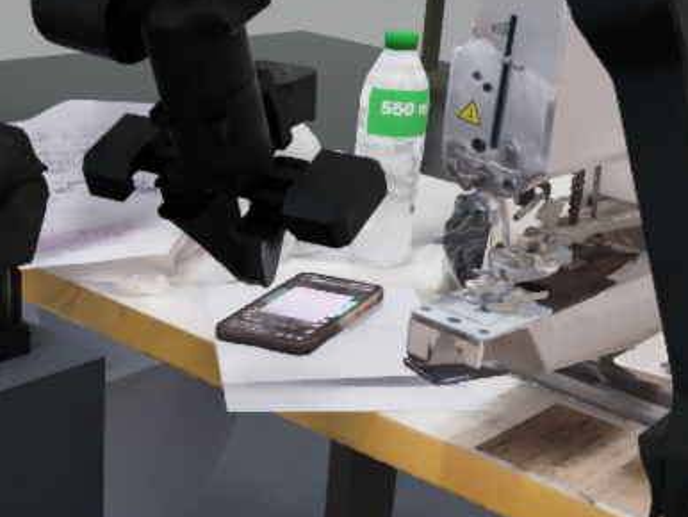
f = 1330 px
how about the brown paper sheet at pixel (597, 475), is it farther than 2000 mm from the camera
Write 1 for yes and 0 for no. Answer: 0
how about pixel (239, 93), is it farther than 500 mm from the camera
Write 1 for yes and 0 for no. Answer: 1
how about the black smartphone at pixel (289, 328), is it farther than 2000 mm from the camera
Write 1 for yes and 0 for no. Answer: 0
